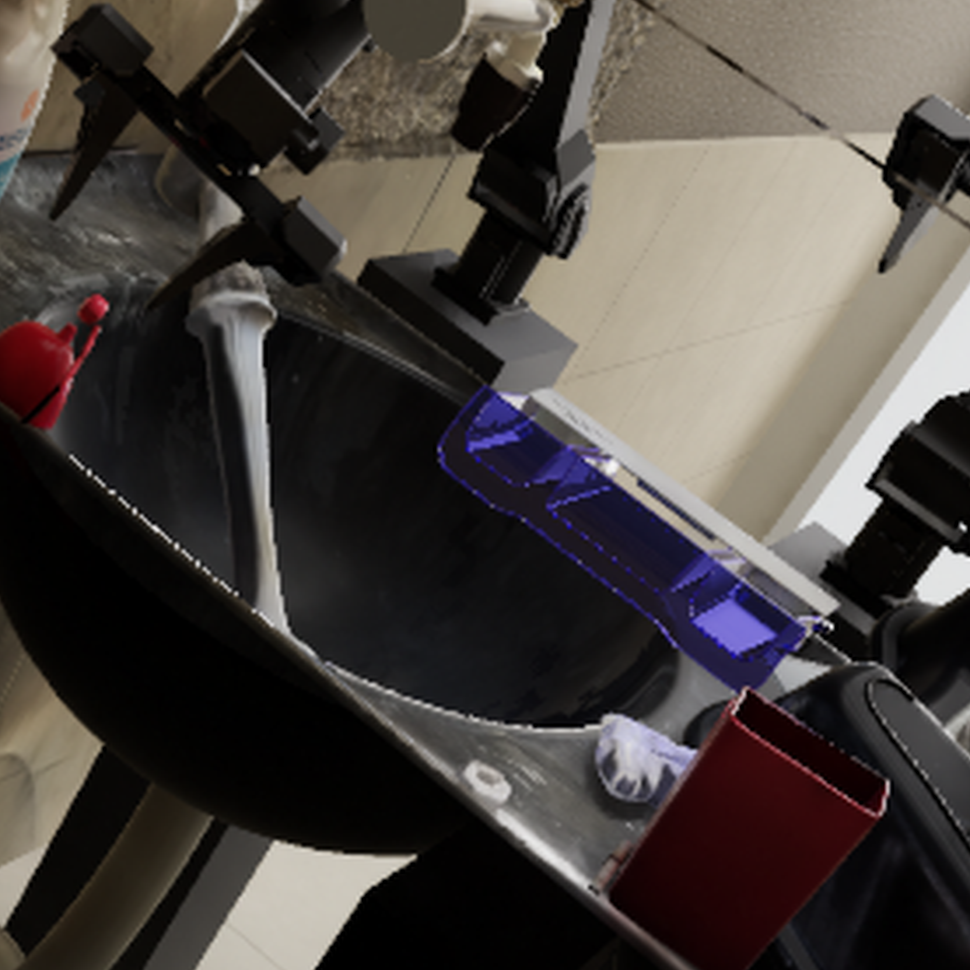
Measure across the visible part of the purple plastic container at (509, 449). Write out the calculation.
Real size ≈ 26.3 cm
Endpoints: (465, 406), (791, 651)
Size in the image = √((791 - 465)² + (651 - 406)²) = 408 px
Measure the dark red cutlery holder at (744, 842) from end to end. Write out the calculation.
Real size ≈ 12.6 cm
Endpoints: (675, 951), (821, 735)
Size in the image = √((821 - 675)² + (951 - 735)²) = 261 px
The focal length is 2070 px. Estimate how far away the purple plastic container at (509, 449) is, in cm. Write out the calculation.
Distance from the camera = focal length × real size / size in the image = 2070 × 26.3 / 408 = 133.4 cm
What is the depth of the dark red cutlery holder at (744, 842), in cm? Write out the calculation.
Distance from the camera = focal length × real size / size in the image = 2070 × 12.6 / 261 = 99.9 cm
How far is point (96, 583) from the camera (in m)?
1.08
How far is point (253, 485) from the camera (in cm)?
133.1
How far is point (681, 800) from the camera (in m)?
0.97
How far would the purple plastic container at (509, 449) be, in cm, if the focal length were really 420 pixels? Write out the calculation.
Distance from the camera = focal length × real size / size in the image = 420 × 26.3 / 408 = 27.1 cm
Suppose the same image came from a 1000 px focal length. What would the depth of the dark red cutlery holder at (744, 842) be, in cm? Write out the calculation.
Distance from the camera = focal length × real size / size in the image = 1000 × 12.6 / 261 = 48.3 cm
